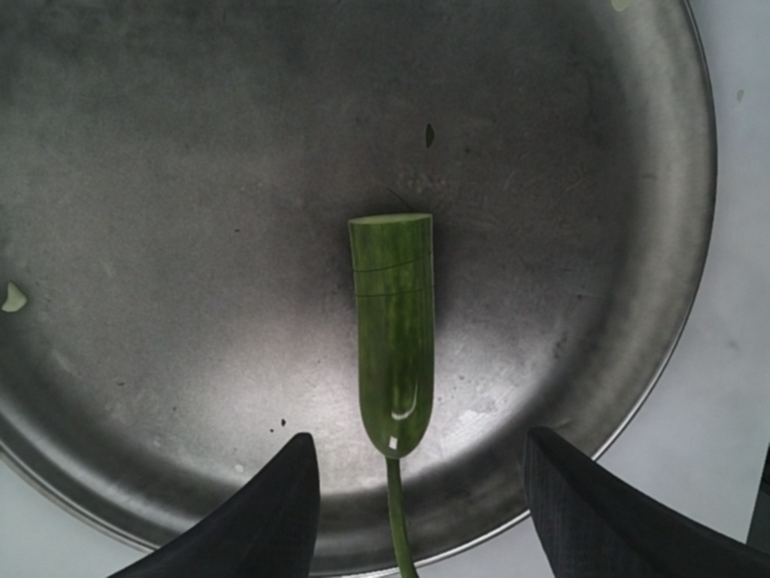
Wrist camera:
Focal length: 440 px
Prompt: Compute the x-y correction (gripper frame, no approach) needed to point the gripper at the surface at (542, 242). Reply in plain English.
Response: Roughly 4.5 cm to the right and 5.2 cm up.

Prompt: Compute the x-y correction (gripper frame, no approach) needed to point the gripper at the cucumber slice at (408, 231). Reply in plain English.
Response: Roughly 0.3 cm to the left and 5.8 cm up.

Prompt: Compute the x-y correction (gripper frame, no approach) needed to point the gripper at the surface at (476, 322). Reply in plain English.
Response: Roughly 2.3 cm to the right and 2.3 cm up.

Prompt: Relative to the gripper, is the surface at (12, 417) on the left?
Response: Yes.

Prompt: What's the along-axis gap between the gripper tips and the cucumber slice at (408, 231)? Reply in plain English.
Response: About 2.6 cm.

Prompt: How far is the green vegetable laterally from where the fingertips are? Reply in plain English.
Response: Approximately 0.5 cm to the left.

